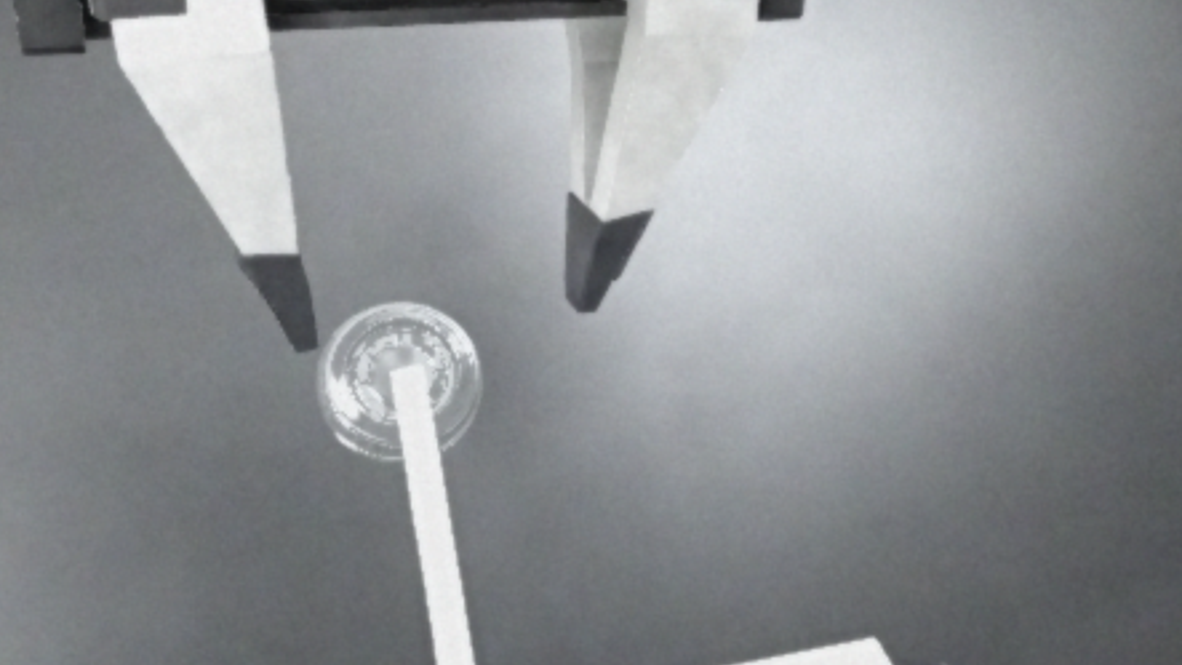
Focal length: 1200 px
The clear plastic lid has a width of 0.046 meters.
